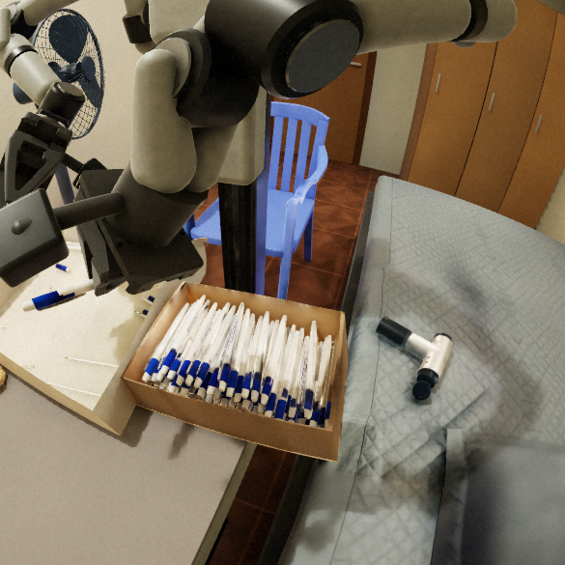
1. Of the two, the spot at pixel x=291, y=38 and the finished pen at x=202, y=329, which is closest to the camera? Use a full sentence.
Of the spot at pixel x=291, y=38 and the finished pen at x=202, y=329, the one in front from the camera's view is the spot at pixel x=291, y=38.
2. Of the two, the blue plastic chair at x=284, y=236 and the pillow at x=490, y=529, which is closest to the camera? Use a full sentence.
Of the blue plastic chair at x=284, y=236 and the pillow at x=490, y=529, the one in front from the camera's view is the pillow.
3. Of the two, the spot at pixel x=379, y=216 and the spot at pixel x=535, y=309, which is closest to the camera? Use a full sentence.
Of the spot at pixel x=379, y=216 and the spot at pixel x=535, y=309, the one in front from the camera's view is the spot at pixel x=535, y=309.
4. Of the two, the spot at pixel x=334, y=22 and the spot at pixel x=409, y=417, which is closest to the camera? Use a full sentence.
Of the spot at pixel x=334, y=22 and the spot at pixel x=409, y=417, the one in front from the camera's view is the spot at pixel x=334, y=22.
